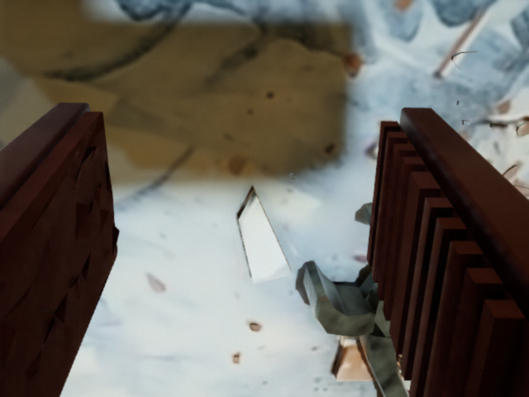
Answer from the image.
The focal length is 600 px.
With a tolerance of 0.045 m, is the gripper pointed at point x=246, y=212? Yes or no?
No.
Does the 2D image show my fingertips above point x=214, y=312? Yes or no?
Yes.
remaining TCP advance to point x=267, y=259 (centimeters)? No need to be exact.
11 cm.
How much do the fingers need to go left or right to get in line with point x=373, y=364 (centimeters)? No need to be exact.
4 cm to the right.
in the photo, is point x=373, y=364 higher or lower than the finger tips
Lower.
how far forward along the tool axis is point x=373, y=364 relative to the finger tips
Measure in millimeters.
98 mm.
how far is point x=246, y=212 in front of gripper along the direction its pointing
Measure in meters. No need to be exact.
0.11 m.
